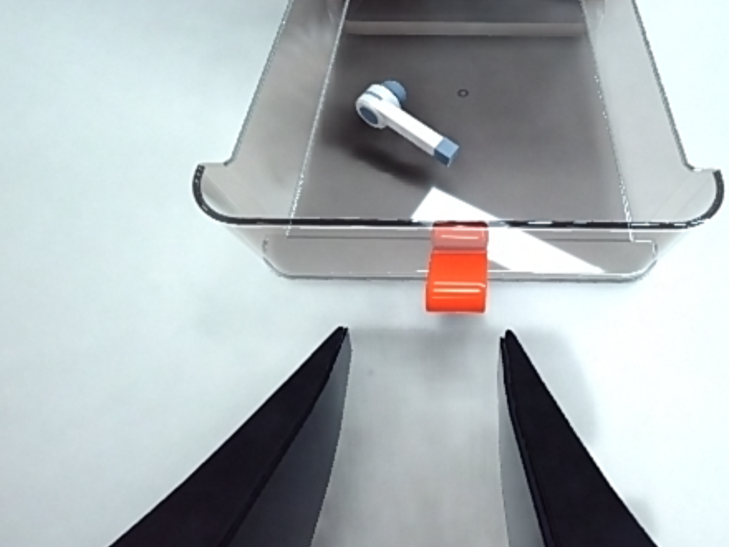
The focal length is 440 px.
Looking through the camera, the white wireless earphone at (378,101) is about 15.2 cm away.
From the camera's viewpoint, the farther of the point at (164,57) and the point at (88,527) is the point at (164,57).
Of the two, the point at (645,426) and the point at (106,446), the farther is the point at (106,446).
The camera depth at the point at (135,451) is 14.9 cm.
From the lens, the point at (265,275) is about 16.1 cm away.
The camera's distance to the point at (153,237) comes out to 17.6 cm.
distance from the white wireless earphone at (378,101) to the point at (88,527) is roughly 14.1 cm
